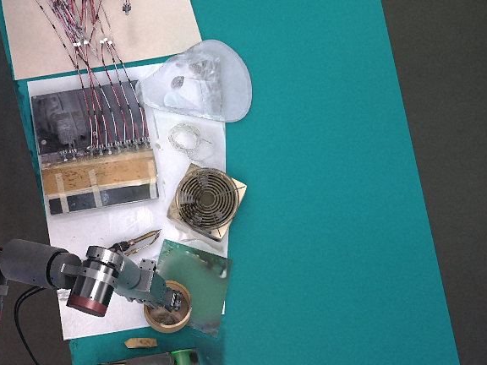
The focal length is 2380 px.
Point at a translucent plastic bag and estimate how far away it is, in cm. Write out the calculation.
Position in the image: (217, 77)
Opposite edges: (157, 69), (251, 87)
Apparent size = sqrt((251 - 157)^2 + (87 - 69)^2) = 96 px
True size ≈ 18.4 cm
Depth = focal length * true size / apparent size = 2380 * 18.4 / 96 = 456.2 cm
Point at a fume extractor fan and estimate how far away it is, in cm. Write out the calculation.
Position in the image: (208, 195)
Opposite edges: (177, 186), (234, 214)
Apparent size = sqrt((234 - 177)^2 + (214 - 186)^2) = 64 px
True size ≈ 12.0 cm
Depth = focal length * true size / apparent size = 2380 * 12.0 / 64 = 446.2 cm
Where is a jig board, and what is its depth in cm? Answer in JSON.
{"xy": [62, 186], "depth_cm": 447.8}
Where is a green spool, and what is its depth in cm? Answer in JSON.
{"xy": [183, 360], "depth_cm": 431.8}
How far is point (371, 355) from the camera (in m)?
4.446
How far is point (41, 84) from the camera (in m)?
4.533
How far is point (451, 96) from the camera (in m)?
5.375
